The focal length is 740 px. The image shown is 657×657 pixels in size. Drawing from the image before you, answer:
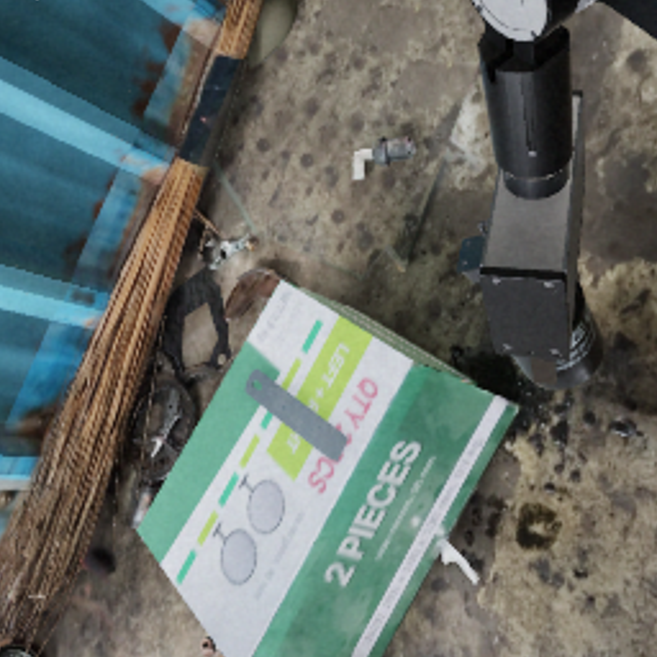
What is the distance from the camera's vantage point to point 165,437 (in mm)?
910

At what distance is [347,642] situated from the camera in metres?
0.665

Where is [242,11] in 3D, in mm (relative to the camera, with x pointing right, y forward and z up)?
(-107, 898, 402)

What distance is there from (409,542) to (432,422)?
0.109 metres

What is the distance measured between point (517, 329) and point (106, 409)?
61.6 centimetres

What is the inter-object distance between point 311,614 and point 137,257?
46.4 cm

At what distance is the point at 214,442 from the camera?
692 millimetres

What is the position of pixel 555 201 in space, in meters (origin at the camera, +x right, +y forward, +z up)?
(0.124, 0.390, 0.070)

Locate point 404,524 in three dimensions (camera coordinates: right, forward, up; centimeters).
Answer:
(6.6, 64.5, -15.6)

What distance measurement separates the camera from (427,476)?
636 mm

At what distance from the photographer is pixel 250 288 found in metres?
0.870

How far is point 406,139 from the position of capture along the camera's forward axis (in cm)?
76.8

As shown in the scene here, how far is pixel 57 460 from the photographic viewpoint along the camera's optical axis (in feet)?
2.964

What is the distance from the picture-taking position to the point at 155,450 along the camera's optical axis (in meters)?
0.909

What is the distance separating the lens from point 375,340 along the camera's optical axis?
0.608m
